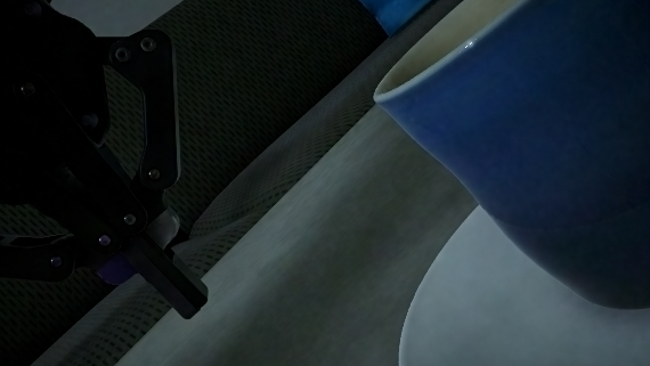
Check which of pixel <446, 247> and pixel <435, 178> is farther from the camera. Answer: Pixel <435, 178>
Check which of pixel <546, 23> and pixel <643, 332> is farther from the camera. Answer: Pixel <643, 332>
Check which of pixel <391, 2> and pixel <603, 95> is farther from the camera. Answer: Pixel <391, 2>
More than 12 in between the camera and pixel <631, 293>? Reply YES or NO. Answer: NO
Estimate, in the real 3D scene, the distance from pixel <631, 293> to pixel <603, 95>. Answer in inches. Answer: Around 1.7 in
